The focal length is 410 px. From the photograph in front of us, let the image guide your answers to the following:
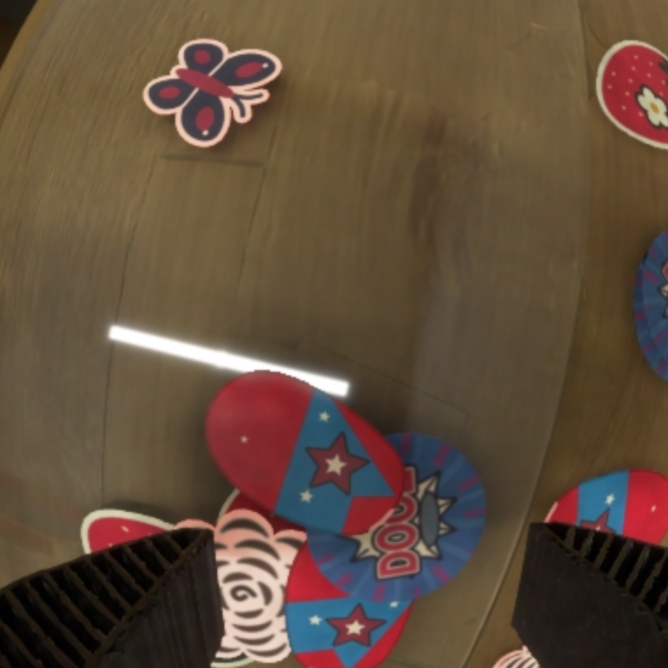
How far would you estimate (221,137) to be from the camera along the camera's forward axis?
0.324 feet

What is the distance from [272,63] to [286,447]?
107mm

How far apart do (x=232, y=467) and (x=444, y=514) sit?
0.058m

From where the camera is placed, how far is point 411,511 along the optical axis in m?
0.099

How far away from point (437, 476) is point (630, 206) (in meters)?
0.112

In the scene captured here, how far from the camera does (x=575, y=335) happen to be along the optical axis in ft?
0.357

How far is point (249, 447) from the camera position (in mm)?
97

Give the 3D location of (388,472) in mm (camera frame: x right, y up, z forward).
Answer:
(14, -35, 98)

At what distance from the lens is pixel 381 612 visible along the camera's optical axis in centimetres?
9.8

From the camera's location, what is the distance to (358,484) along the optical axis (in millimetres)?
97

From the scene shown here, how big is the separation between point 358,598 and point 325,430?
5.2 cm

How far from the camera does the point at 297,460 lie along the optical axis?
97mm

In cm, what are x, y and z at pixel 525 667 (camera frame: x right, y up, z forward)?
(7.4, -12.6, 10.6)

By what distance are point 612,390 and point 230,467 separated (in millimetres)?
119

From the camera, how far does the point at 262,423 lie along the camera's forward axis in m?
0.098

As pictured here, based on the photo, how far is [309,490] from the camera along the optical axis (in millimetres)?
97

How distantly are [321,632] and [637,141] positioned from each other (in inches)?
7.80

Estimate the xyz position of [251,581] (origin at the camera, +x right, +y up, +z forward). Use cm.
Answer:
(-2.3, -6.8, 9.7)
